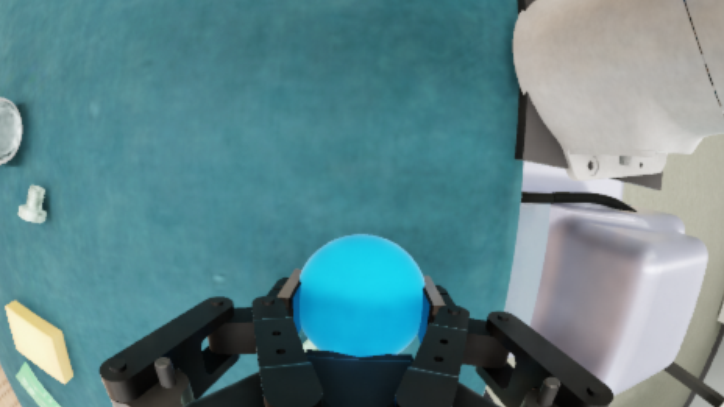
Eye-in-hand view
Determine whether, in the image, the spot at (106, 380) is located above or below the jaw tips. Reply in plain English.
The spot at (106, 380) appears below the jaw tips in the image.
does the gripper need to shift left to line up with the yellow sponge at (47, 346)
Yes
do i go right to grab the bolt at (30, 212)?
No
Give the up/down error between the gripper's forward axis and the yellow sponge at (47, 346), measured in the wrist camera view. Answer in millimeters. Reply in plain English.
In the wrist view, the vertical jog that puts the tool tip in line with the yellow sponge at (47, 346) is 110 mm down.
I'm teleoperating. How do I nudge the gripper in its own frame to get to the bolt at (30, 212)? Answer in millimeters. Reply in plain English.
The fingertips will meet the bolt at (30, 212) after a gripper-frame move of 291 mm left, 36 mm up and 14 mm forward.
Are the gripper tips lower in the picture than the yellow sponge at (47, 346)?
No.
